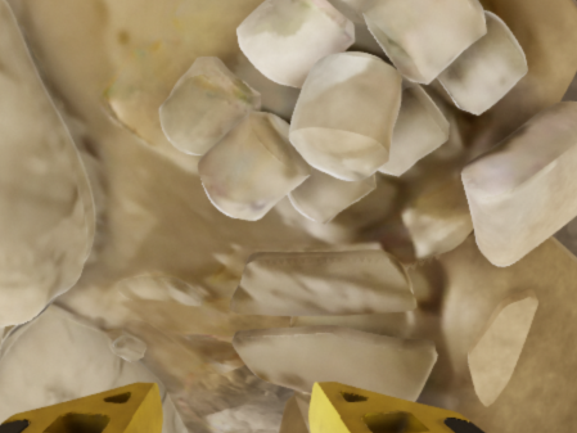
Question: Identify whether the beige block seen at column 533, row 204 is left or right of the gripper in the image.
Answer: right

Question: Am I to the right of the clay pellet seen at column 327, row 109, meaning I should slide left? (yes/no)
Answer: No

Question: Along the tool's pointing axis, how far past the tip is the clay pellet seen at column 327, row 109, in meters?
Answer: 0.073

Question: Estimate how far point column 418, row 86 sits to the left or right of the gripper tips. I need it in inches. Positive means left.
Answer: -3.3

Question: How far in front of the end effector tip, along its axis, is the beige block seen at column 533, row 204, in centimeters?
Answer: 7.4

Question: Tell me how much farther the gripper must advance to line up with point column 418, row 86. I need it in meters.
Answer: 0.101

